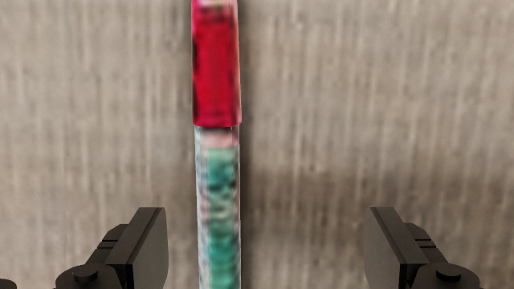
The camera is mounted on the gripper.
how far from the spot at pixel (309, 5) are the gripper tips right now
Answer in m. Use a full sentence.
The spot at pixel (309, 5) sits 0.084 metres from the gripper's fingertips.
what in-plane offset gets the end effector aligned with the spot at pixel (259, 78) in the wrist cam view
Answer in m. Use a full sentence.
The end effector points straight at the spot at pixel (259, 78) after shifting 0.003 metres left and 0.040 metres up.
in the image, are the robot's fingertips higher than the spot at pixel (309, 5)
No.
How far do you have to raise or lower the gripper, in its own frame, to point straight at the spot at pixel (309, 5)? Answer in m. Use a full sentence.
The up/down offset of the spot at pixel (309, 5) from the tool axis, in the gripper's own frame, is 0.065 metres up.
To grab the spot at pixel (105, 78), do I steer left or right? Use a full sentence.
The side of the gripper that the spot at pixel (105, 78) is on is the left.
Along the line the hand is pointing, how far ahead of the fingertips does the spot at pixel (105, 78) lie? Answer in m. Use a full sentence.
The approach depth from the fingertips to the spot at pixel (105, 78) is about 0.050 metres.
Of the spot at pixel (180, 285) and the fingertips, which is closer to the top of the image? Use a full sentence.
The fingertips are closer to the top edge than the spot at pixel (180, 285).
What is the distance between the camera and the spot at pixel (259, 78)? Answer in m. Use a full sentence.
The distance from the camera to the spot at pixel (259, 78) is 0.190 metres.
